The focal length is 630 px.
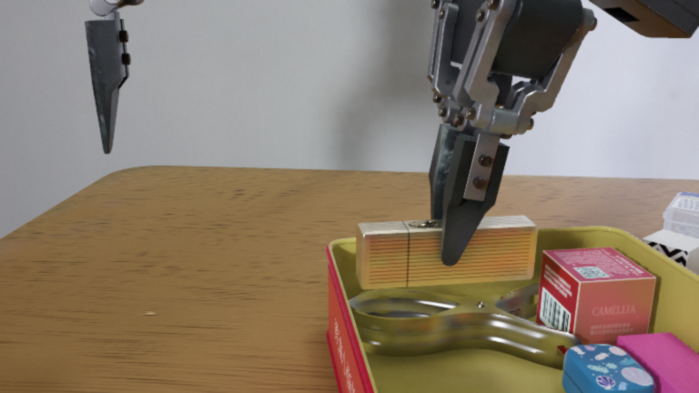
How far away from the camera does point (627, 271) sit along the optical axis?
0.333 m

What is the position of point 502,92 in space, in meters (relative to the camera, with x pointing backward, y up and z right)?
(-0.296, 0.049, 0.072)

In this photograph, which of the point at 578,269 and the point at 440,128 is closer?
the point at 440,128

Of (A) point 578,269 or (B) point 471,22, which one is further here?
(A) point 578,269

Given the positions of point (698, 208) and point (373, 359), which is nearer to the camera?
point (373, 359)

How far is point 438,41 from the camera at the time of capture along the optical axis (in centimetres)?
29.5

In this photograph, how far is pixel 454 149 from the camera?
0.906ft

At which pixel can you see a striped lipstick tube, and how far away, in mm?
(385, 263), 289 mm

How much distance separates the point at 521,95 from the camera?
256 millimetres

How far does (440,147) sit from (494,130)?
0.143 ft

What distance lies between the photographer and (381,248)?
0.287 meters

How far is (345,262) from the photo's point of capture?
1.186ft

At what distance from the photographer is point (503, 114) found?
25.3 centimetres

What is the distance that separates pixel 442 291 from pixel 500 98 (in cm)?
13.1

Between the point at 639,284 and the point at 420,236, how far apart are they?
0.125 m

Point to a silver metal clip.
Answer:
(489, 324)

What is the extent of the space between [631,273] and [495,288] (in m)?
0.079

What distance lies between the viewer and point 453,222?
281 millimetres

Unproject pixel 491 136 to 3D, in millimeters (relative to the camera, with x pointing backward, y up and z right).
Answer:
(-267, 26, 60)
